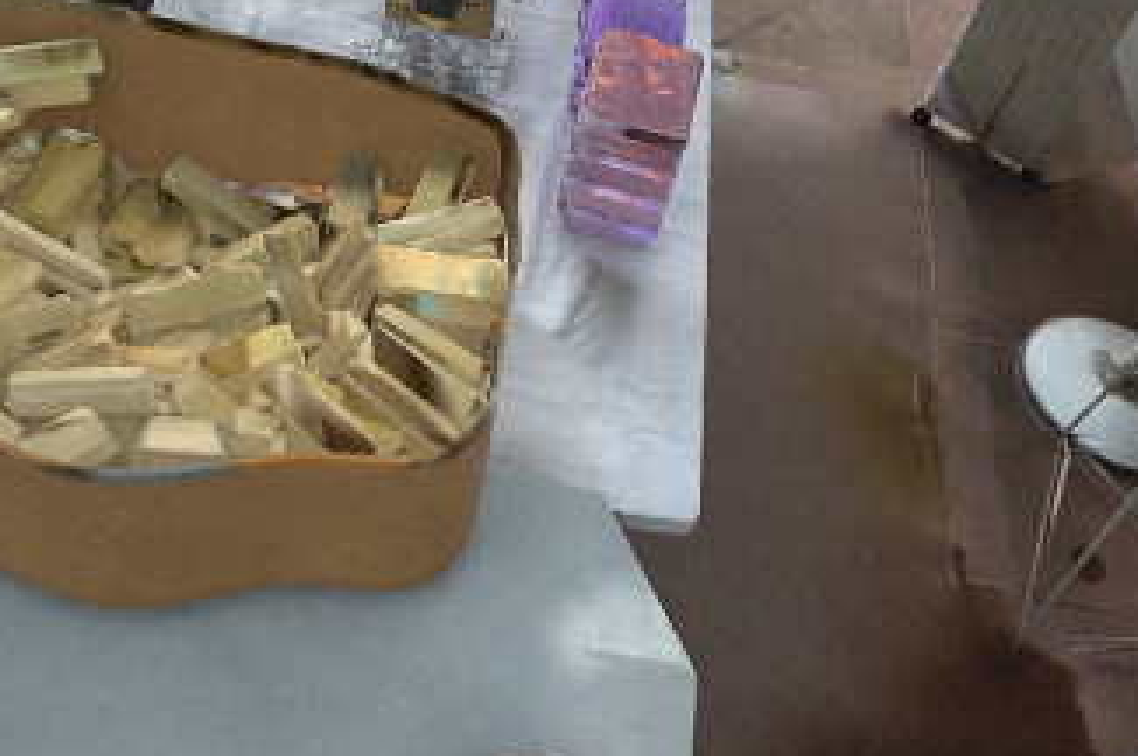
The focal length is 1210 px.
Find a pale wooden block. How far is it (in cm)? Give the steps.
Location: (442, 278)
Edges: (375, 264), (504, 283)
Size in pixels = √((504 - 375)² + (283 - 264)²) = 130 px
Actual size ≈ 10.7 cm
Depth = focal length · actual size / size in pixels = 1210 · 10.7 / 130 = 99.6 cm
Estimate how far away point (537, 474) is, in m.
1.161
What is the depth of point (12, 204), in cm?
106.8
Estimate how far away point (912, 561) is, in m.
2.125
